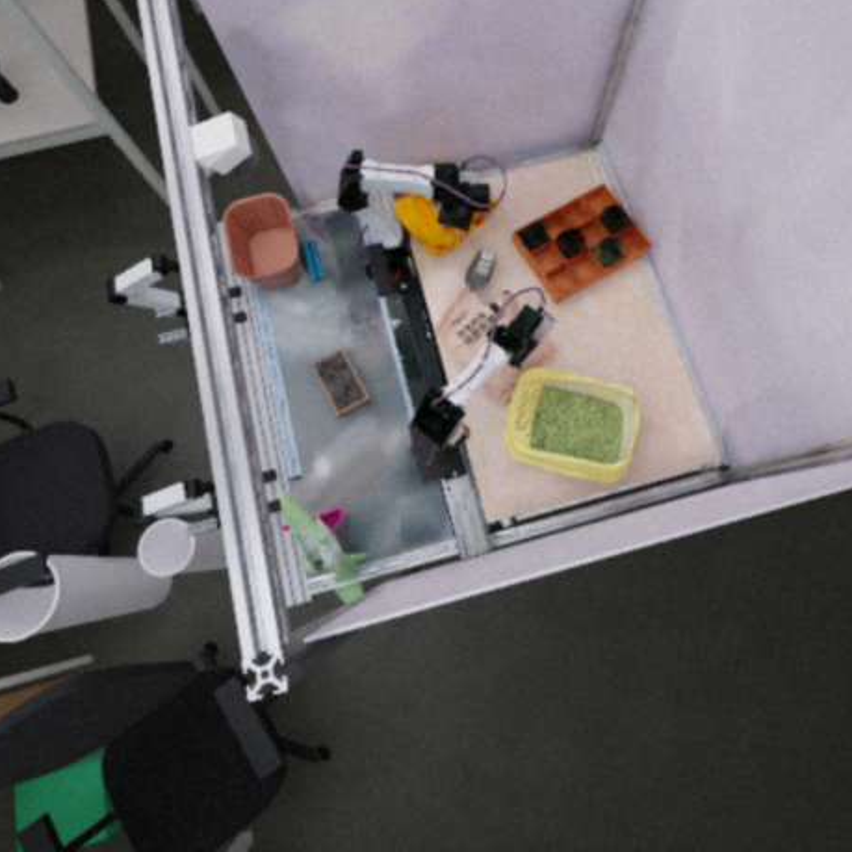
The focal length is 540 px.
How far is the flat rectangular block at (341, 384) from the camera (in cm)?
171.9
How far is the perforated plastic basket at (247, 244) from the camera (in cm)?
161.4
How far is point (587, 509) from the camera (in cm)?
157.1
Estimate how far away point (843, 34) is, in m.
0.877
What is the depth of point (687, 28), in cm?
125.8
